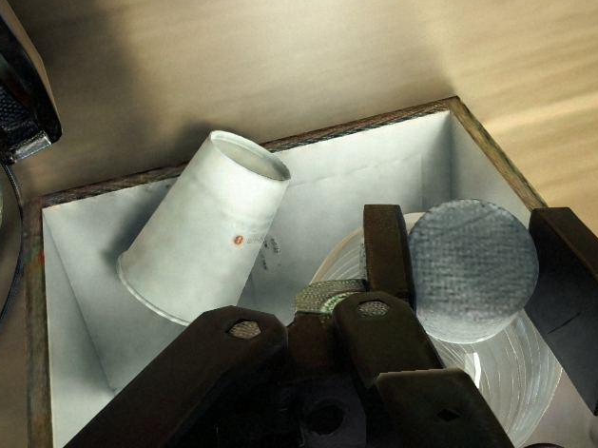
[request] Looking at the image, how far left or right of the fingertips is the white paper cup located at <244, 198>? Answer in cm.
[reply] 6.0 left
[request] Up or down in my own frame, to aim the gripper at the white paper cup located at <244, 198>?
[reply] down
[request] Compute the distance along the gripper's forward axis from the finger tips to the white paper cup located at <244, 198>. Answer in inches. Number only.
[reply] 13.4
